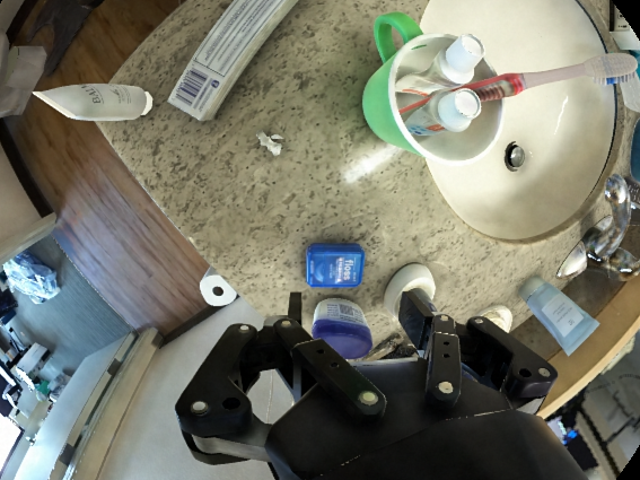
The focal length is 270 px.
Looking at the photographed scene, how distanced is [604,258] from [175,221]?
0.533 meters

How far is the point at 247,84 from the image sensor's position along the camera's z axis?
0.185 m

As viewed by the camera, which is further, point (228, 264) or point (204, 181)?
point (228, 264)

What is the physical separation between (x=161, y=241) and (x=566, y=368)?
56.45 inches

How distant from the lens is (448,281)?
0.272 metres

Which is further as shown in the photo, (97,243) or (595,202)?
(97,243)

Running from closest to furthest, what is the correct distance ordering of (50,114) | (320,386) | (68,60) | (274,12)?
(320,386)
(274,12)
(68,60)
(50,114)

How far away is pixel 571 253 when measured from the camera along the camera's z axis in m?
0.267

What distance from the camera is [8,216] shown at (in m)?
0.702

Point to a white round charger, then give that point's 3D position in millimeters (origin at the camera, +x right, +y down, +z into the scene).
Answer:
(393, 295), at (71, 53, 249)

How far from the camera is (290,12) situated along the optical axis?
0.161m

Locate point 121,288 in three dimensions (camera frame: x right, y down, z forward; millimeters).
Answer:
(-1153, 282, 1243)

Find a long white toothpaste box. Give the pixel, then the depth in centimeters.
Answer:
(269,9), 13.7 centimeters

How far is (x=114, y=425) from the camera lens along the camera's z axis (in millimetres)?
774

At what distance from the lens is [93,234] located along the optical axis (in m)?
1.097

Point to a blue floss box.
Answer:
(329, 260)

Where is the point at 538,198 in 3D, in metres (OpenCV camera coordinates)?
(0.375, -0.072, 0.349)

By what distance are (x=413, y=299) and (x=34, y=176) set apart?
6.446 feet

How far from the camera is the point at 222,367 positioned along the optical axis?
0.269ft

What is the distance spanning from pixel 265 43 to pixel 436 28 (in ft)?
0.759

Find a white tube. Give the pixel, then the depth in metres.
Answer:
(89, 95), 0.101 metres
